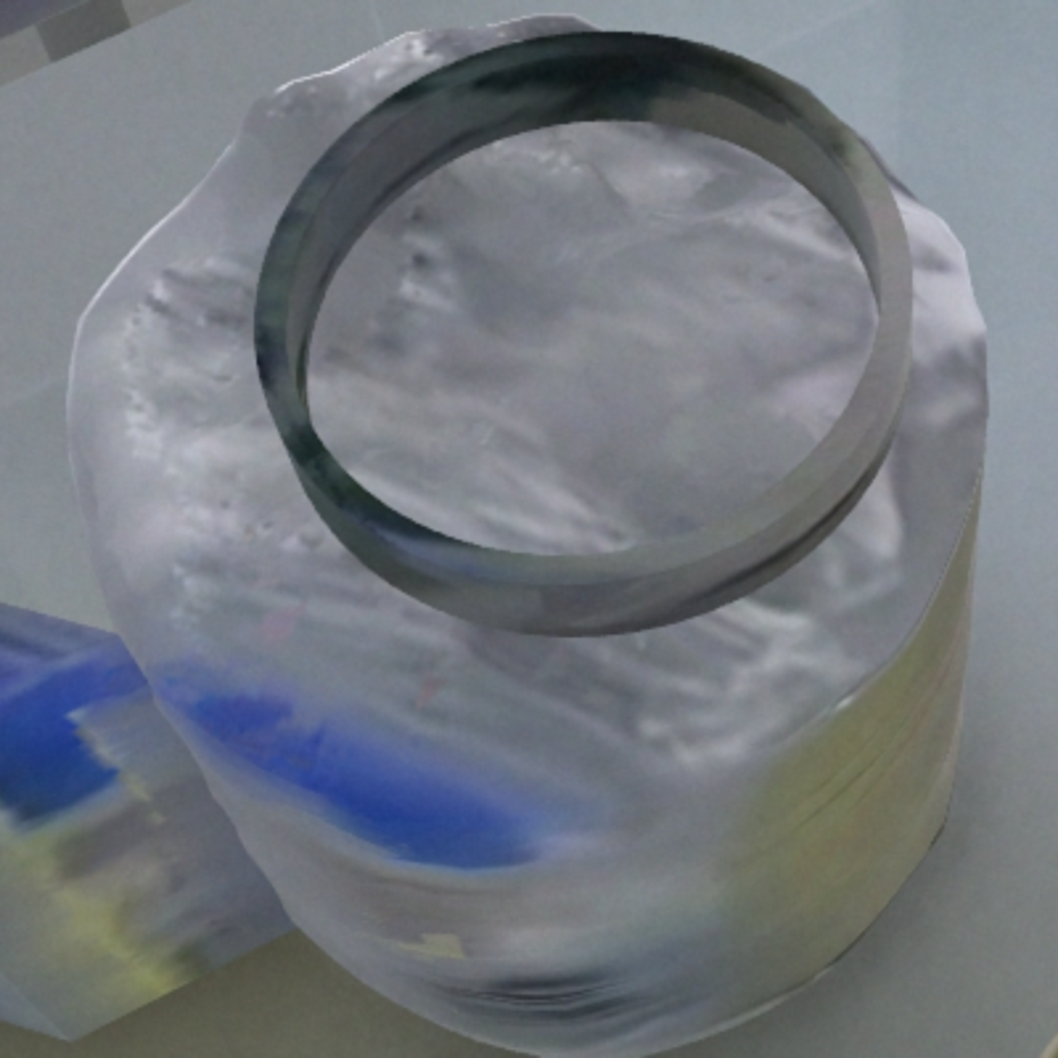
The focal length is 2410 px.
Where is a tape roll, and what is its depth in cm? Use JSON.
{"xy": [398, 548], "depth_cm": 29.4}
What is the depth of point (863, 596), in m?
0.307
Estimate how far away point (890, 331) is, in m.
0.301
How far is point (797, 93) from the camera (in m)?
0.320
